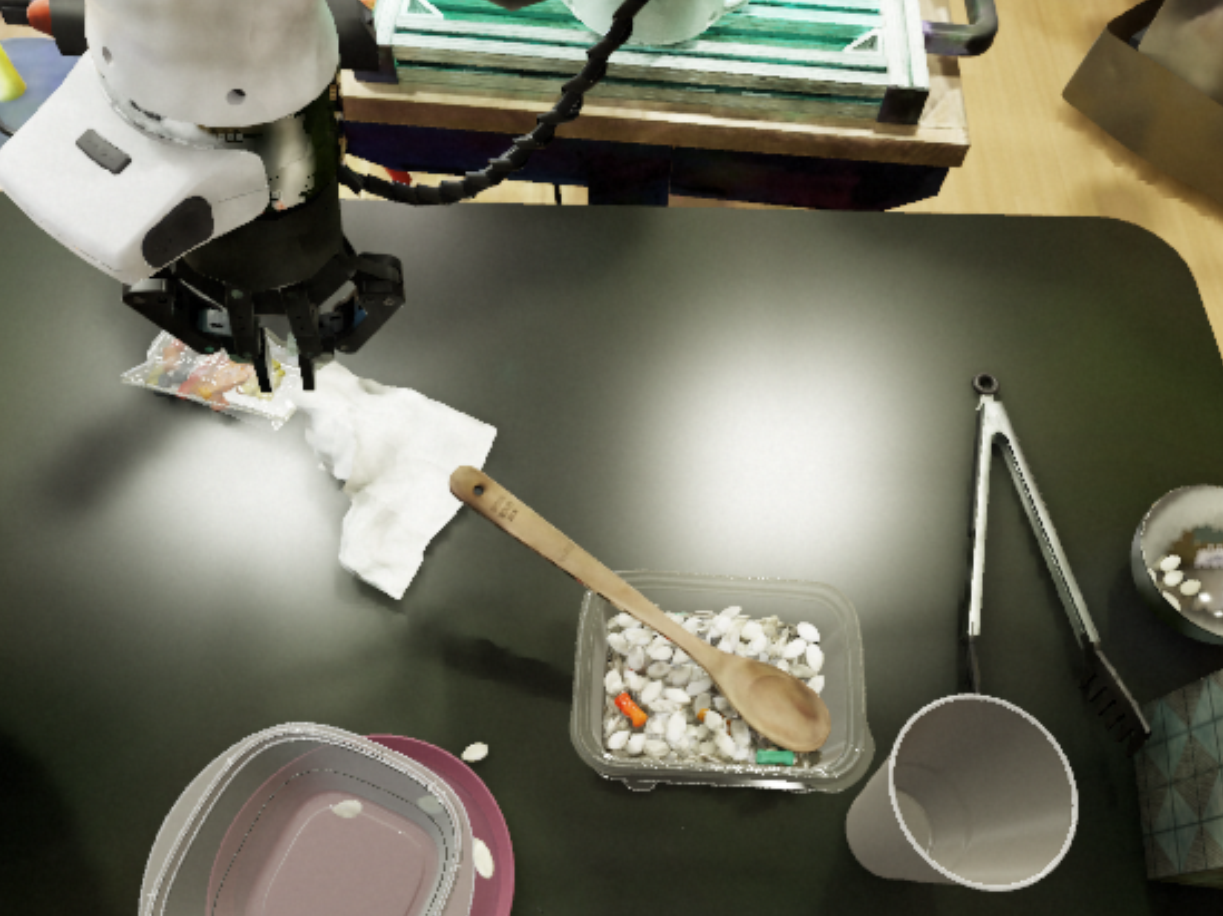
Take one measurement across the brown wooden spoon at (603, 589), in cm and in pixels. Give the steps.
Real size ≈ 29.9 cm
Opposite edges: (448, 486), (826, 738)
Size in the image = √((826 − 448)² + (738 − 486)²) = 454 px
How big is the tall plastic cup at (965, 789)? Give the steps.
Real size ≈ 11.0 cm
Opposite edges: (871, 778), (1077, 804)
Size in the image = √((1077 − 871)² + (804 − 778)²) = 208 px
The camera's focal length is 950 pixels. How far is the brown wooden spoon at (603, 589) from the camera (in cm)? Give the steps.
Depth = focal length × real size / size in the image = 950 × 29.9 / 454 = 62.6 cm
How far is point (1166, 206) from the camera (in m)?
1.920
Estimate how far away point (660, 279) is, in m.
0.834
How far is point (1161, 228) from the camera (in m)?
1.893
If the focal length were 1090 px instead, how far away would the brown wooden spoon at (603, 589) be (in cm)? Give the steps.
Depth = focal length × real size / size in the image = 1090 × 29.9 / 454 = 71.8 cm
